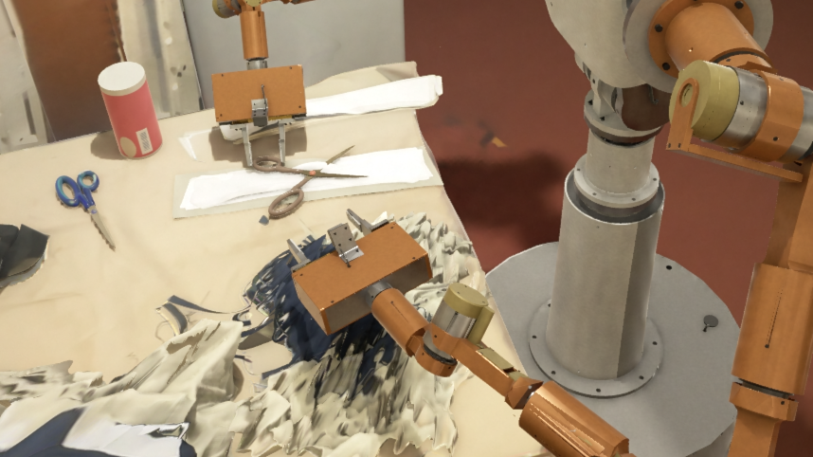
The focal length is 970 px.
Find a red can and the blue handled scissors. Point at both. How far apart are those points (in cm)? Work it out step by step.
Red can: pixel (131, 119), depth ~ 167.1 cm
Blue handled scissors: pixel (85, 198), depth ~ 164.6 cm
Offset across the image ~ 15.2 cm
Depth offset = 167.1 - 164.6 = 2.5 cm
Total distance = sqrt(offset across the image**2 + depth offset**2) = sqrt(15.2**2 + 2.5**2) = 15.4 cm
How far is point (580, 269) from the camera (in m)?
1.659
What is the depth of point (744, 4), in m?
1.088
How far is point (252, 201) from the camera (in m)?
1.619
